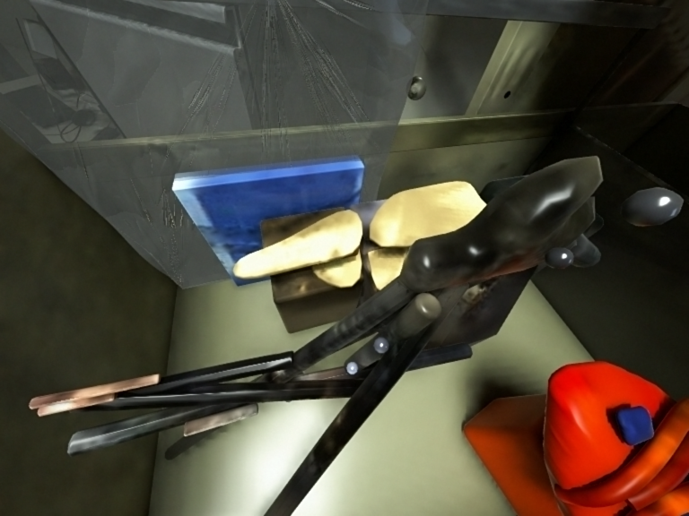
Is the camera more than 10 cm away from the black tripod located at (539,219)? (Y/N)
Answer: N
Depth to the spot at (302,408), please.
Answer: Looks like 21.8 cm.
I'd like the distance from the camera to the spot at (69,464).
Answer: 12.9 cm from the camera.
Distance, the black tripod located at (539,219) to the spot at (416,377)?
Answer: Looks like 23.2 cm.
